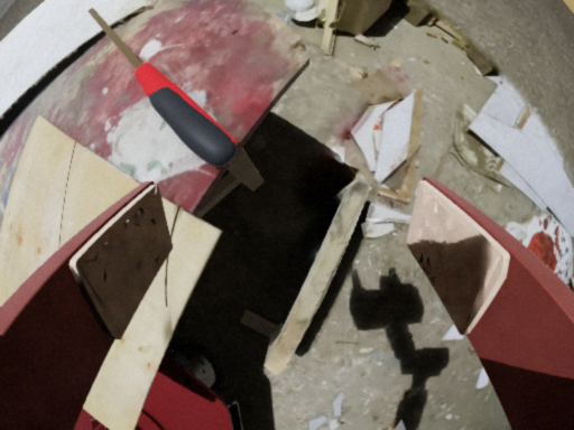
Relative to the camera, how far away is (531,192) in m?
0.63

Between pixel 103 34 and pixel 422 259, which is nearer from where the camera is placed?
pixel 422 259

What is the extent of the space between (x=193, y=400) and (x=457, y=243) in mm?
552

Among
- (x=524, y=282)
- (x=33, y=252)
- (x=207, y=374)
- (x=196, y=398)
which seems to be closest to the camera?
(x=524, y=282)

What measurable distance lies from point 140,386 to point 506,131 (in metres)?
1.10

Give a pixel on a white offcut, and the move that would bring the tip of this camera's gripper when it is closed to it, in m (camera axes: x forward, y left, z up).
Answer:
(527, 143), offset (0.556, -0.874, 0.259)

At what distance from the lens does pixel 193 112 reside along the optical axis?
0.19 m

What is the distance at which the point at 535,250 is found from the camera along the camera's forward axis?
0.63 m

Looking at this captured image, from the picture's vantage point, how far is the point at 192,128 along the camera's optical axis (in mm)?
187

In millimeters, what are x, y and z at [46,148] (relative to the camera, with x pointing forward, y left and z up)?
(209, 288, 80)

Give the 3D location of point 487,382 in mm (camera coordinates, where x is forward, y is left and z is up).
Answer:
(602, -727, -609)

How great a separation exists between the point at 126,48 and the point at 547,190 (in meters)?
1.23

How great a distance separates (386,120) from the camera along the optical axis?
63.0 centimetres

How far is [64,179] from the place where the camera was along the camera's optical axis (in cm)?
20.6

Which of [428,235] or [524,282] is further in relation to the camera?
[428,235]

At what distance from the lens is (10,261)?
20.5 centimetres

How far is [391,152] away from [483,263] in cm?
65.7

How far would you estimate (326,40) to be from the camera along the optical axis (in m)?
0.65
